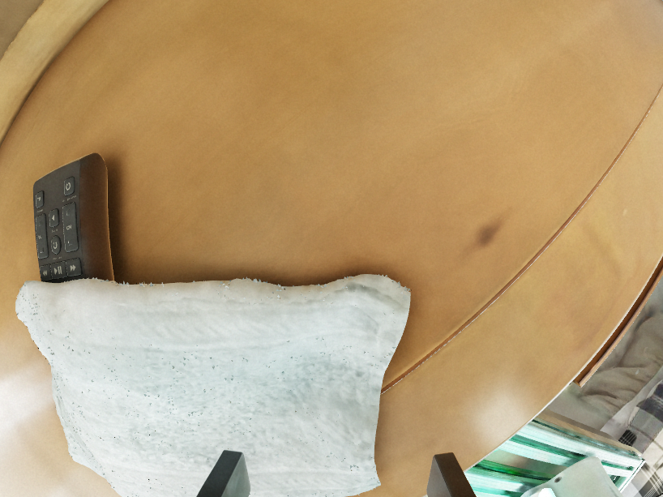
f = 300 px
The lateral move that lines the hand up with the spot at (480, 374) is 7cm right.
Measured from the fingertips in the gripper frame, the white towel at pixel (322, 366) lies 1cm left, 3cm up and 3cm forward.
Getting the fingertips onto the spot at (333, 177) requires moving 0cm left, 11cm up and 3cm forward.
